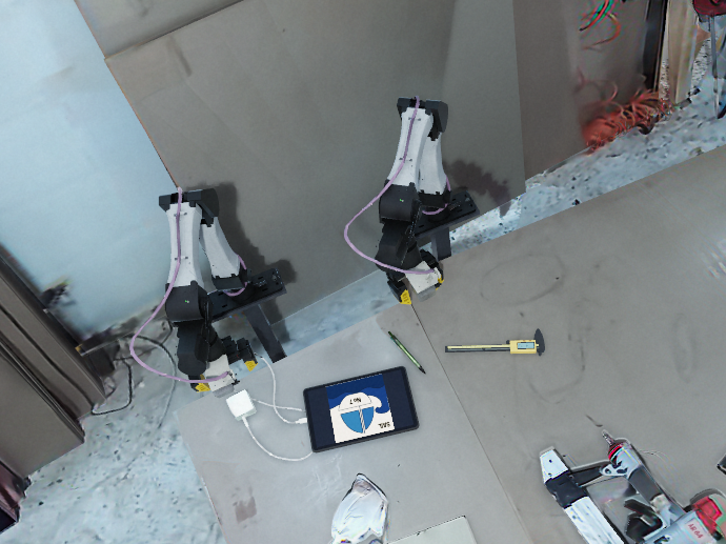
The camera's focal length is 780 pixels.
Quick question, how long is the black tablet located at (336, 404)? About 0.25 m
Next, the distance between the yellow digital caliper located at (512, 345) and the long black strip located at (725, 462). About 0.52 m
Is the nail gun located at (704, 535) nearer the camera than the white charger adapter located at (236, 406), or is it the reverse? The nail gun
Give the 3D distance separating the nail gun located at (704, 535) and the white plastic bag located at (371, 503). About 0.67 m
